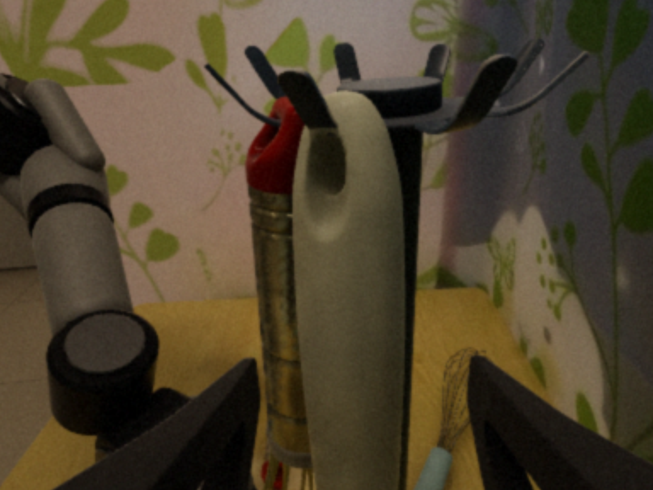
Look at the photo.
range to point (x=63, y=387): 28.0 cm
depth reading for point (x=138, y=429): 29.3 cm
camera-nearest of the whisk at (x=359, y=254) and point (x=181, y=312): the whisk at (x=359, y=254)
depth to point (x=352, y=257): 9.1 cm
